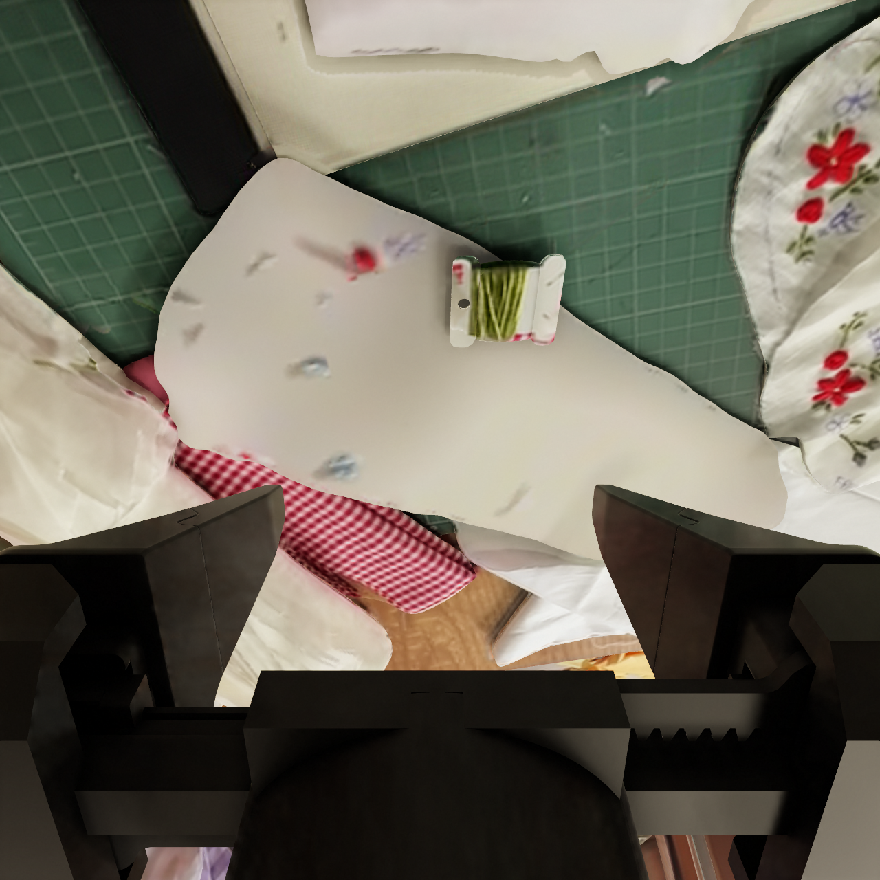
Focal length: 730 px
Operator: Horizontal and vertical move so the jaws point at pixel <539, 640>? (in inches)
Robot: Correction is 2.3 inches right and 7.3 inches down.
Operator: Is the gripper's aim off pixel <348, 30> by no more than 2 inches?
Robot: No.
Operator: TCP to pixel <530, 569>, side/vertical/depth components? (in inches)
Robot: 1.8 inches right, 4.8 inches down and 5.4 inches forward to get there.
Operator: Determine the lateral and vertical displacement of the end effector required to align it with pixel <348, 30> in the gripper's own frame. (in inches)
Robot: The sideways and vertical offset from the gripper's axis to pixel <348, 30> is 0.9 inches left and 4.5 inches up.
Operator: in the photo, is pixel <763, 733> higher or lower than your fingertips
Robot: In the photo, pixel <763, 733> appears lower than the fingertips.
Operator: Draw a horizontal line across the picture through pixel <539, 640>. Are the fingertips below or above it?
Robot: The fingertips appear above pixel <539, 640> in the picture.
